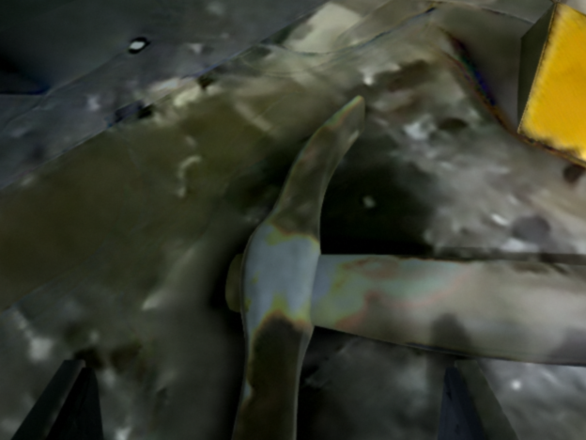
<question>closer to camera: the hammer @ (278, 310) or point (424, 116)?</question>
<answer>The hammer @ (278, 310).</answer>
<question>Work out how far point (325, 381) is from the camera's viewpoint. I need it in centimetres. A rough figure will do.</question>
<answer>Roughly 19 centimetres.</answer>
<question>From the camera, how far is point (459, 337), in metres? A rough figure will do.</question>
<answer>Roughly 0.18 metres.</answer>
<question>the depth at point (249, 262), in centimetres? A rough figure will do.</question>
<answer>Roughly 19 centimetres.</answer>
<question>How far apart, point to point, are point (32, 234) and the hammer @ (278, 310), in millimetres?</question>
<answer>Roughly 93 millimetres.</answer>
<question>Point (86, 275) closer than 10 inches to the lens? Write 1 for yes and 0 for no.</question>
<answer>1</answer>
